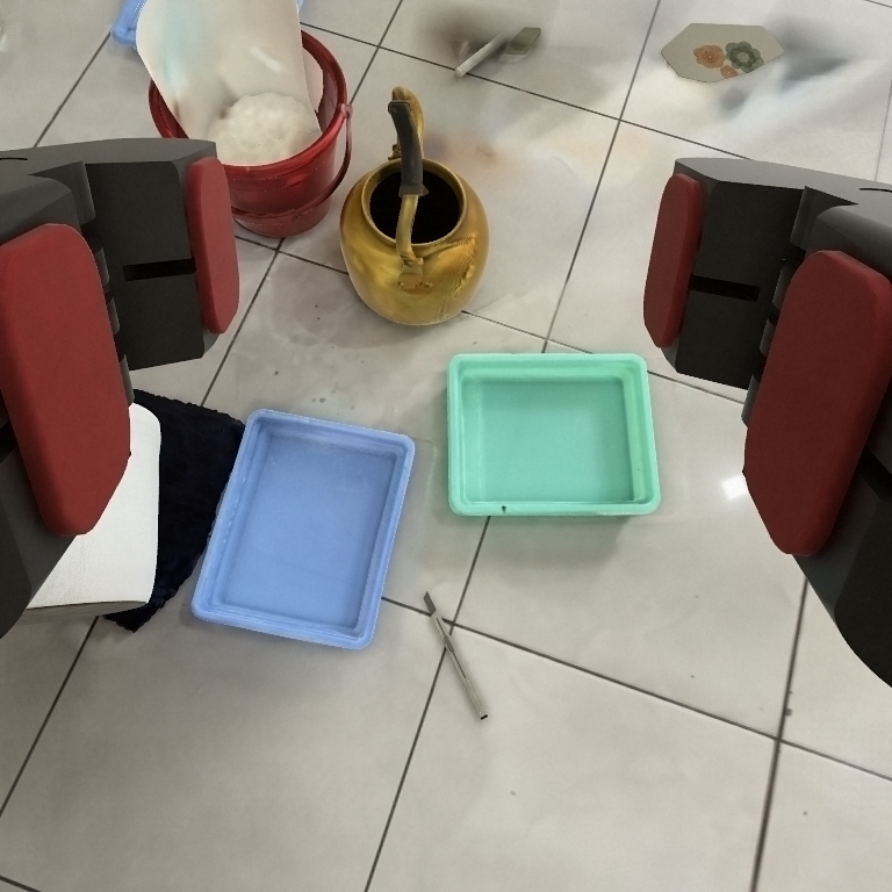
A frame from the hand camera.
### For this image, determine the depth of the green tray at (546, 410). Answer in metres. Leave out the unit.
0.905

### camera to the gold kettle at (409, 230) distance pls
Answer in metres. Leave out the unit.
0.731

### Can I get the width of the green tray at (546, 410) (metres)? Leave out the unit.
0.268

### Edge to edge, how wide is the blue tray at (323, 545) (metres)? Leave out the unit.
0.214

